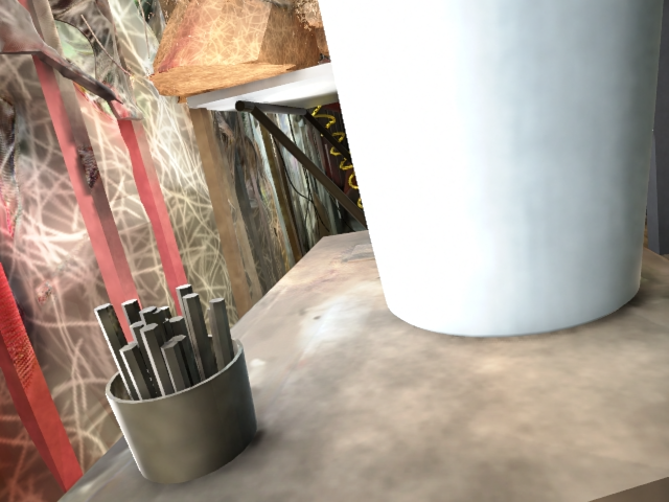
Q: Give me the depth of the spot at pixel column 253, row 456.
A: 224 mm
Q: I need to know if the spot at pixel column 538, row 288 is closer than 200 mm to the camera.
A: nope
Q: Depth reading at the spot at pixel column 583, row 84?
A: 240 mm
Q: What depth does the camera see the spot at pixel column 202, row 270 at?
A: 747 mm
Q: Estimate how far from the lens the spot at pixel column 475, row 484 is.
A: 180 mm
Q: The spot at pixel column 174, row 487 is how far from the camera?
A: 213 mm
